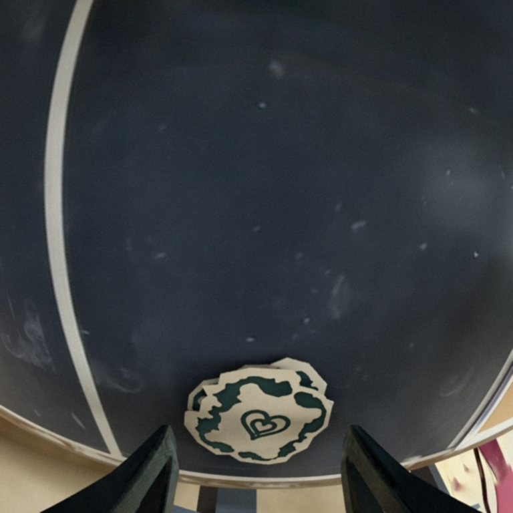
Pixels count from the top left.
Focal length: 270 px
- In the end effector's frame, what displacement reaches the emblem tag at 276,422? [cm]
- 0.7cm right, 0.3cm up and 0.8cm forward
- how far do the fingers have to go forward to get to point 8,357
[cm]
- approximately 1.2cm
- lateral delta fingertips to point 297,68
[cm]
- 1.1cm right
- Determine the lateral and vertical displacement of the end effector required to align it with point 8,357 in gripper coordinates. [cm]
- 13.5cm left and 1.3cm up
